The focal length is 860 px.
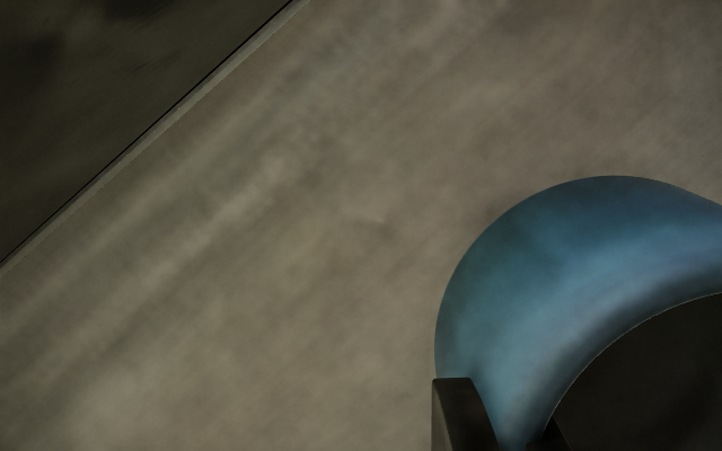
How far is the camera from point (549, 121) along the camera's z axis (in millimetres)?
276

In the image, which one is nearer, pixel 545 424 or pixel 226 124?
pixel 545 424

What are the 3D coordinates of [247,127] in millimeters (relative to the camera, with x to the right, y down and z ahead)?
(-35, -30, 266)

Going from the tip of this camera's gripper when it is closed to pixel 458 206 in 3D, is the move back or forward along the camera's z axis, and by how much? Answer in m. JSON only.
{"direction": "forward", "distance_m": 0.116}

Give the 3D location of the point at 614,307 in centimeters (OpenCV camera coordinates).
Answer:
(3.9, 1.3, 13.1)

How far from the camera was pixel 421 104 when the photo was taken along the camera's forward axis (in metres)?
0.274

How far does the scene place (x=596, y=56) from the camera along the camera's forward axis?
0.892ft

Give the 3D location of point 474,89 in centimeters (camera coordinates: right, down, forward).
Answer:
(3.6, -4.3, 27.3)

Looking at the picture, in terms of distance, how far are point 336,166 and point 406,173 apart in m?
0.023

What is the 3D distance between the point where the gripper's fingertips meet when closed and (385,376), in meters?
0.129

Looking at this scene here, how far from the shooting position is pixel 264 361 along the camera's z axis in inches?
11.38

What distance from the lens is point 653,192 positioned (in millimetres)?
178

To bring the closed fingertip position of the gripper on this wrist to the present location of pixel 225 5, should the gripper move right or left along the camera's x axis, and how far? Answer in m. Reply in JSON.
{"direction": "left", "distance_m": 0.043}

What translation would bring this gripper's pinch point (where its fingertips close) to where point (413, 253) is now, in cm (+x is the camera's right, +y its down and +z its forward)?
(-0.6, -3.0, 11.9)

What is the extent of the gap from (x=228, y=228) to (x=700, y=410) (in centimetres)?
15.1

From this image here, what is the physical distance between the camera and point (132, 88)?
127 mm

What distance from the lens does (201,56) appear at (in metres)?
0.126

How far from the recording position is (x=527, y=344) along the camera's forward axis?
14.1 cm

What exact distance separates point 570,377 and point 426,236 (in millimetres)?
151

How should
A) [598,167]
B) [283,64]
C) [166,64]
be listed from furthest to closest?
1. [598,167]
2. [283,64]
3. [166,64]

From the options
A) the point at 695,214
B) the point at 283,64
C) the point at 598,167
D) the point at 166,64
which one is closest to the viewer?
the point at 166,64

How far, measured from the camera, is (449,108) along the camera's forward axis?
274mm

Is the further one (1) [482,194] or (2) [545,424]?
(1) [482,194]

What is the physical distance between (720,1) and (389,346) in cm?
15.3

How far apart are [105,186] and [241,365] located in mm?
78

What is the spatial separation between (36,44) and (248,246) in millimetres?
160

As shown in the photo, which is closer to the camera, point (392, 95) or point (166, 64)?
point (166, 64)
